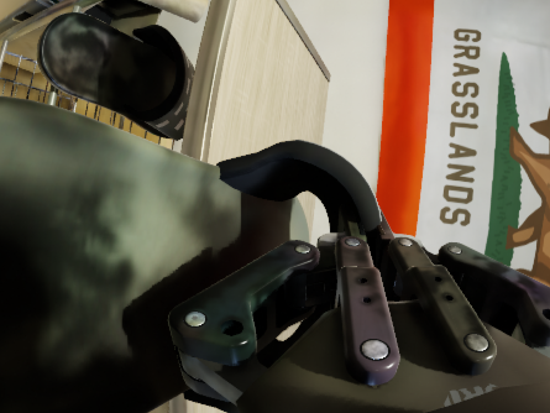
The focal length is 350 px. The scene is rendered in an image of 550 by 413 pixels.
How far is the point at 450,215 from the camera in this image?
803 millimetres

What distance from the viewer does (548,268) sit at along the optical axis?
2.303ft

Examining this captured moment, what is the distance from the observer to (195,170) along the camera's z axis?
0.418ft

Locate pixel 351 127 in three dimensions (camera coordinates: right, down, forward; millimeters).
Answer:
(204, -211, 910)

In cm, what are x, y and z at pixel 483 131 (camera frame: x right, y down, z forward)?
(52.9, -19.1, 76.9)

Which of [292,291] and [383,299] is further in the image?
[292,291]

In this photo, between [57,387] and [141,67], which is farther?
[141,67]

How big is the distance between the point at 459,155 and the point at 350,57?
1.325 feet

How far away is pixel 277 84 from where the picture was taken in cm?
32.0

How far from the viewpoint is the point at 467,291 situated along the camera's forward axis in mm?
118

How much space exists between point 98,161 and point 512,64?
3.277 feet

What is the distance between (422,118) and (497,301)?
830 mm

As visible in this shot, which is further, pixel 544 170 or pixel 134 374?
pixel 544 170

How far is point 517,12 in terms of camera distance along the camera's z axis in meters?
0.712

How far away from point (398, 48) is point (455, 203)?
1.461 ft

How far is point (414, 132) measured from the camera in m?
0.835

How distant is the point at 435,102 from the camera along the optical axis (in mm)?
814
